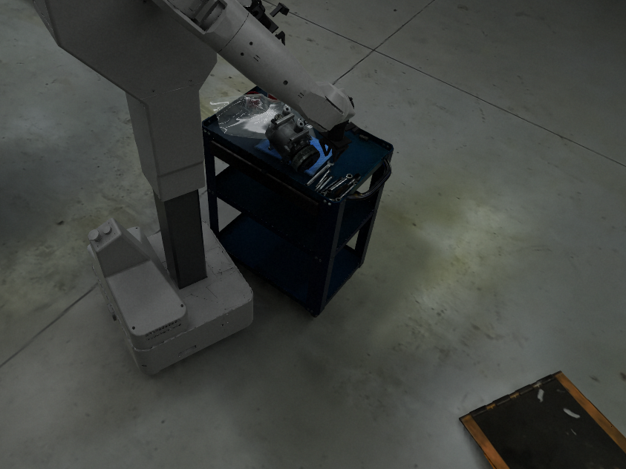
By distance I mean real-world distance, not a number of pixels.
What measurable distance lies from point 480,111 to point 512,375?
187.7cm

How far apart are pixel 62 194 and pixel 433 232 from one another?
1.898 m

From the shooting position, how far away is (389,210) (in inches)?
115.93

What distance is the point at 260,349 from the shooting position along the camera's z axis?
2.363 meters

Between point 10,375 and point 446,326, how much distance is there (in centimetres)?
182.8

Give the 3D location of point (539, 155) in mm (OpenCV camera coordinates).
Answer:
(1405, -490, 3359)

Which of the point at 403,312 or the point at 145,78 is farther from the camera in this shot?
the point at 403,312

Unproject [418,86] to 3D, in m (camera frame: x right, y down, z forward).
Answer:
(0.715, -1.003, 3.692)

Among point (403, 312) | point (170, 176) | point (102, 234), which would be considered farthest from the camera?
point (403, 312)

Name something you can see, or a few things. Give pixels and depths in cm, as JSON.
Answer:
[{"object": "silver metal compressor", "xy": [291, 133], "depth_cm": 188.6}]

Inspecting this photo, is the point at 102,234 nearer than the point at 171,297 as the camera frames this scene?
Yes

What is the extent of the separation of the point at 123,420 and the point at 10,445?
0.386 meters

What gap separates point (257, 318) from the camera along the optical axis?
2455mm

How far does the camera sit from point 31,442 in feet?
6.719

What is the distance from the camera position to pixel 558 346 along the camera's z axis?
8.223ft

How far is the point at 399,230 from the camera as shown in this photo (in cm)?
286.2

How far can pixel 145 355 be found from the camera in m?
2.053

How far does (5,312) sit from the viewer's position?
236.6cm
